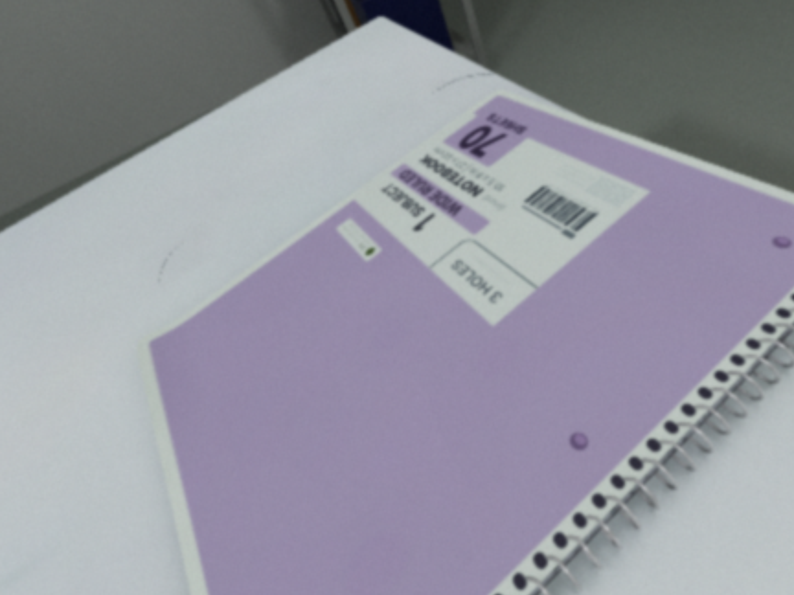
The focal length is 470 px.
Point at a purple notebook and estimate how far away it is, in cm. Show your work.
Location: (555, 379)
Edges: (189, 589), (768, 183)
Apparent span = sqrt((768 - 189)**2 + (589 - 183)**2) = 707 px
Actual span ~ 26.3 cm
Distance = focal length * actual span / apparent span = 470 * 26.3 / 707 = 17.5 cm
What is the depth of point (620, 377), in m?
0.159
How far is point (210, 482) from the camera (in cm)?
18.5
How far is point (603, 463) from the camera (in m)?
0.144
